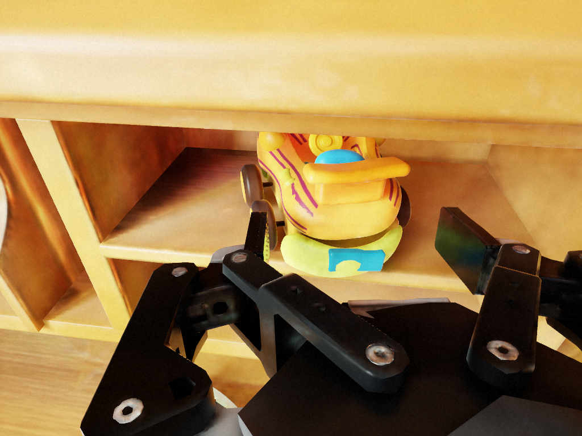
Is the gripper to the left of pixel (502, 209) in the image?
yes
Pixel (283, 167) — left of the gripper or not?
yes
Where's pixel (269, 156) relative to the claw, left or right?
I'm going with left.
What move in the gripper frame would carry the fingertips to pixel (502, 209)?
Shift 11.6 cm to the right, 2.3 cm down and 6.1 cm forward.
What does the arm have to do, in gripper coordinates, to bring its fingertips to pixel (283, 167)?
The TCP reaches pixel (283, 167) after a tool-frame translation of 3.1 cm to the left, 1.7 cm up and 3.1 cm forward.
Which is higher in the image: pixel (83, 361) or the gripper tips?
The gripper tips are higher in the image.
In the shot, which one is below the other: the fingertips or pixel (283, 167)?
In the shot, the fingertips are below pixel (283, 167).
